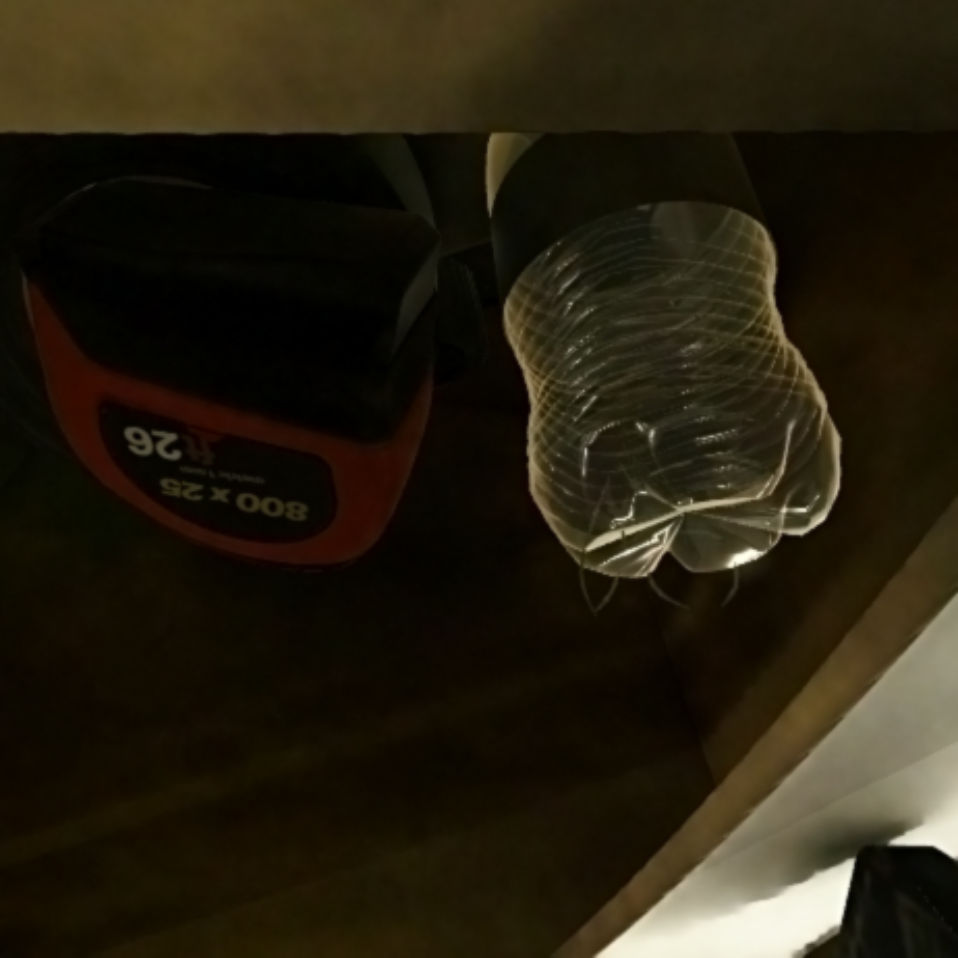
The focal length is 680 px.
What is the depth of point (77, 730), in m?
0.178
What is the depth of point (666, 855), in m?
0.053
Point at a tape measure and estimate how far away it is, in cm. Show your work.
Position in the image: (229, 409)
Edges: (39, 354), (431, 400)
Span in the image = sqrt((431 - 39)^2 + (400 - 354)^2) = 395 px
Real span: about 7.8 cm
Distance = focal length * real span / span in the image = 680 * 7.8 / 395 = 13.4 cm
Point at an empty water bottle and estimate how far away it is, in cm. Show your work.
Position in the image: (612, 328)
Edges: (527, 382), (787, 338)
Span in the image = sqrt((787 - 527)^2 + (382 - 338)^2) = 264 px
Real span: about 5.3 cm
Distance = focal length * real span / span in the image = 680 * 5.3 / 264 = 13.7 cm
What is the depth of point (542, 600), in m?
0.220
